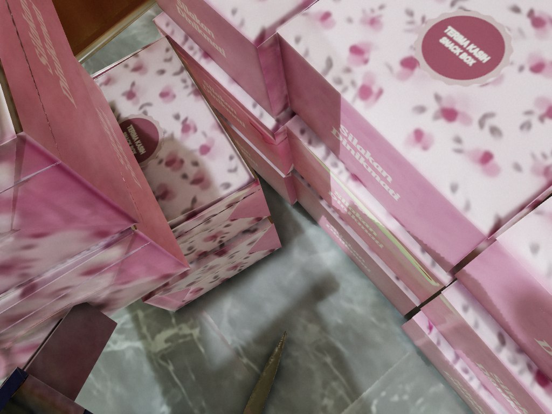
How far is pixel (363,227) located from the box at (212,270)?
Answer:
13.4 cm.
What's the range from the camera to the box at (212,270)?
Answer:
35.8 cm.
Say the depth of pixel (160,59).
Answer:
31.8 cm.
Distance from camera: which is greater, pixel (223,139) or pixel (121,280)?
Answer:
Pixel (223,139).
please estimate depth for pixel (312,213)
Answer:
39.2 cm.
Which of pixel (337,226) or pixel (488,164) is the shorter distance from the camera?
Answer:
Pixel (488,164).
